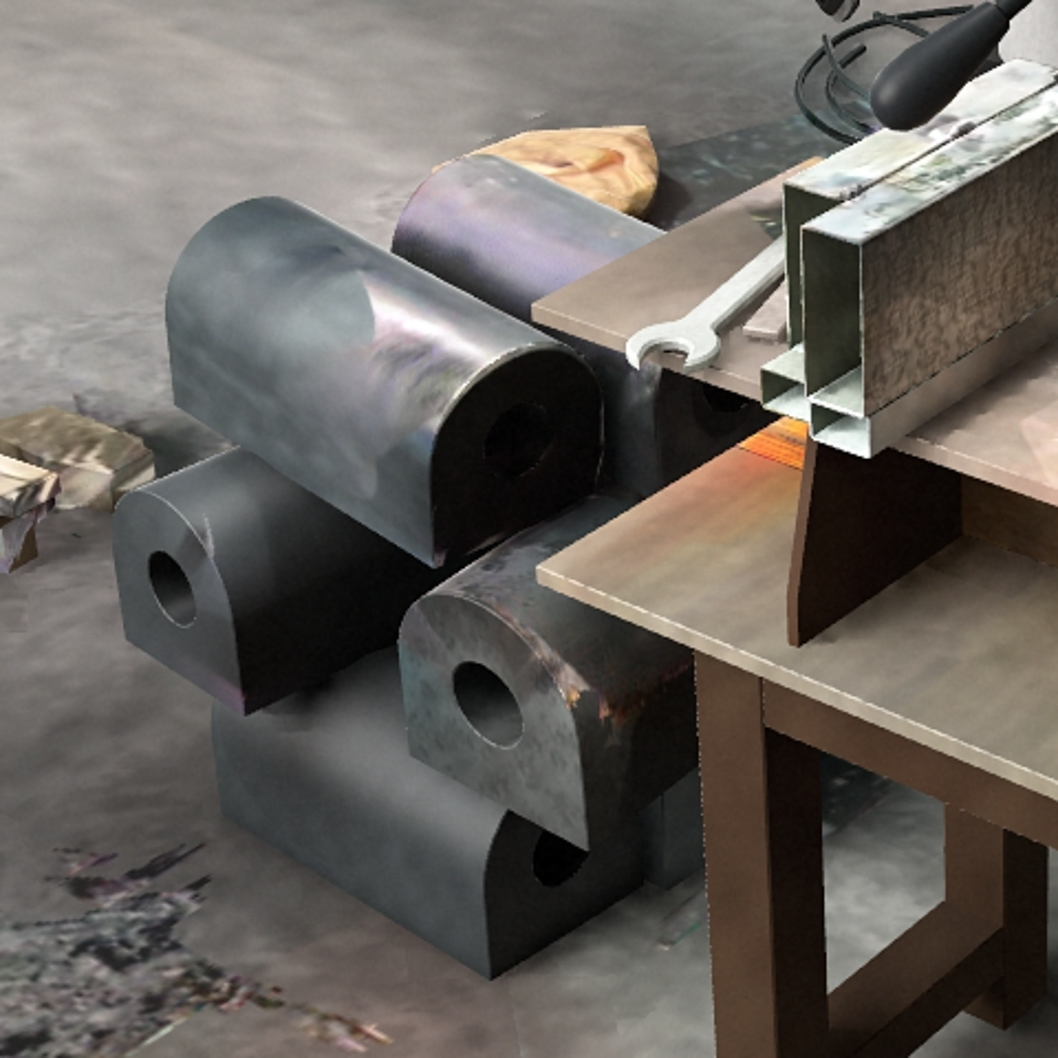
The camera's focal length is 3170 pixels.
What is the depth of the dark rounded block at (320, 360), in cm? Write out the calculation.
Physical size ≈ 33.4 cm
Edges: (170, 280), (581, 500)
Apparent size = √((581 - 170)² + (500 - 280)²) = 466 px
Distance from the camera = focal length × physical size / apparent size = 3170 × 33.4 / 466 = 227.2 cm
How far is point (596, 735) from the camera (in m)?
2.024
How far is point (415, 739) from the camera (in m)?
2.116
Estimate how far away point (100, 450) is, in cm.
272.3
